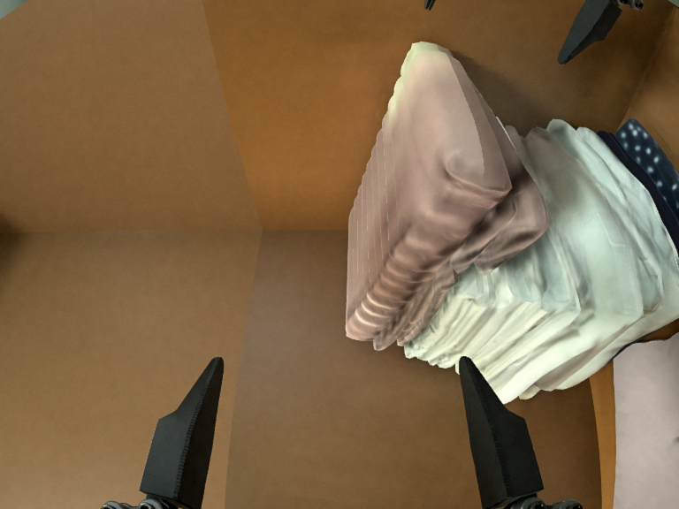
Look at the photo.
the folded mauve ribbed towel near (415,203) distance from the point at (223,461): 457 millimetres
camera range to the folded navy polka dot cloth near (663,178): 279 millimetres
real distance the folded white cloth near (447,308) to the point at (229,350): 368 millimetres
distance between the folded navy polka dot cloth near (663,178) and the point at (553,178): 174 millimetres
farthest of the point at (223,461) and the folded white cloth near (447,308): the point at (223,461)
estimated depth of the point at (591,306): 247 millimetres
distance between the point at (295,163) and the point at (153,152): 248 millimetres
